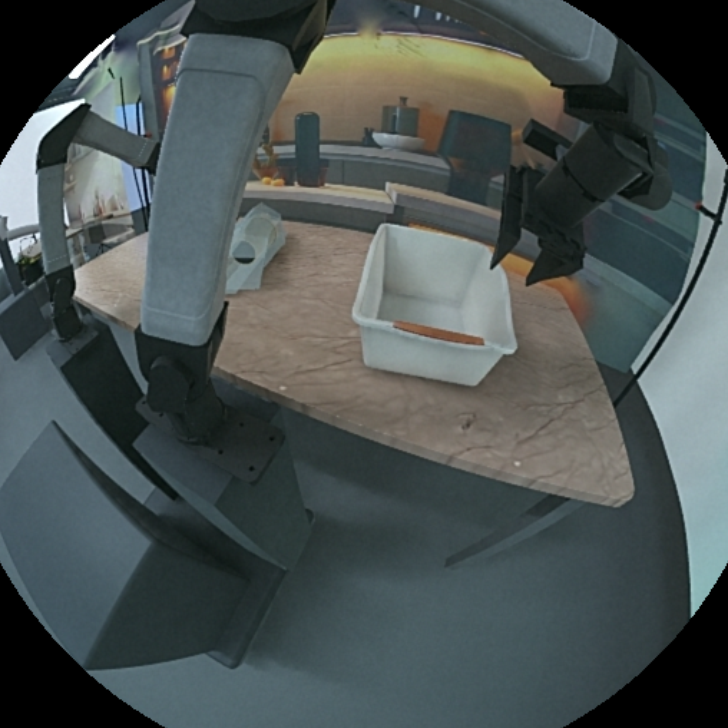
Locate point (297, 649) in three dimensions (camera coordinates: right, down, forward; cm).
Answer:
(-19.9, 85.5, 53.0)

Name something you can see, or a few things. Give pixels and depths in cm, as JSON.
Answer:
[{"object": "white crate", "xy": [434, 323], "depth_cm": 48.3}]

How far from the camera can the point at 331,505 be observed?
929 millimetres

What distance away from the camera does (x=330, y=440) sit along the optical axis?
1134 mm

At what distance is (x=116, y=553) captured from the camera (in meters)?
0.211

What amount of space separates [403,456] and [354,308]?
0.915 meters

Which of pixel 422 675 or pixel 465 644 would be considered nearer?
pixel 422 675

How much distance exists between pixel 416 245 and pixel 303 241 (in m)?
0.402

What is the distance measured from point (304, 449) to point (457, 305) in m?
0.832

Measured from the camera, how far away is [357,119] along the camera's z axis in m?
0.590

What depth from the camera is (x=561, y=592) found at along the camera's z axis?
25.46 inches

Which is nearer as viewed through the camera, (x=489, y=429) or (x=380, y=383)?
(x=489, y=429)

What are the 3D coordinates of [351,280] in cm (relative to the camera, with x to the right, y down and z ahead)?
(-2.6, -17.6, 58.3)

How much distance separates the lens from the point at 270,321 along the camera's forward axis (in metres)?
0.448

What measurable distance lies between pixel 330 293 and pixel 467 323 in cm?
26.1

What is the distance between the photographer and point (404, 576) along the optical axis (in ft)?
2.458

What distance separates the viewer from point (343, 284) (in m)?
0.565

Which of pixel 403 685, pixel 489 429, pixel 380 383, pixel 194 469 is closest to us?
pixel 194 469
